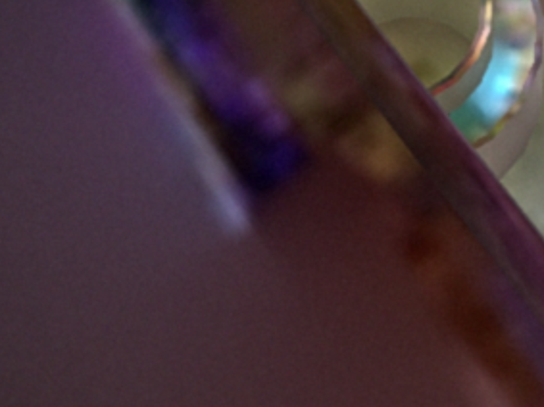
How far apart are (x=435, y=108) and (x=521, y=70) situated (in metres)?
0.10

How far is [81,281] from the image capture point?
0.484 feet

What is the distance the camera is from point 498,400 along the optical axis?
0.13 m

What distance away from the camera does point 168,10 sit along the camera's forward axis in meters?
0.15

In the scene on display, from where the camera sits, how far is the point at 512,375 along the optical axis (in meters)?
0.13

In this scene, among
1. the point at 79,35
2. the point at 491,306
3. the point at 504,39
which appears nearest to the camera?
the point at 491,306

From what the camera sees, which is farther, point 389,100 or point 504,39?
point 504,39

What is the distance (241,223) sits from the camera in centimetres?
14.2

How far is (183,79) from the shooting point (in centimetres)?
14.8

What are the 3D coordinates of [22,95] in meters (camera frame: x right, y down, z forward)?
(-0.031, -0.013, 0.155)

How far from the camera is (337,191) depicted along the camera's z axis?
0.454 ft

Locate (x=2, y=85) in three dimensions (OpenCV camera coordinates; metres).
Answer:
(-0.033, -0.015, 0.156)

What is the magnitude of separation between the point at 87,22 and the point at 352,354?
0.05m

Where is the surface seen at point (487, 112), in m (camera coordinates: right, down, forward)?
(0.040, -0.017, 0.226)

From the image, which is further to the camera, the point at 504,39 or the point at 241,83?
the point at 504,39

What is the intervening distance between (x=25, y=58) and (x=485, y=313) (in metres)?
0.07

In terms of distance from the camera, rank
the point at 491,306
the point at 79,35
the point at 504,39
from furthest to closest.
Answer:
the point at 504,39 → the point at 79,35 → the point at 491,306

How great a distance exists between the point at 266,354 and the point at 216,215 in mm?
17

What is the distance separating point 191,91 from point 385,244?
0.03m

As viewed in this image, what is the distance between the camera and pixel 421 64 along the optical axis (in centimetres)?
26.0

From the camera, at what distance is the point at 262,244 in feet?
0.46

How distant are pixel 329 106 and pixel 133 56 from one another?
2.6 centimetres
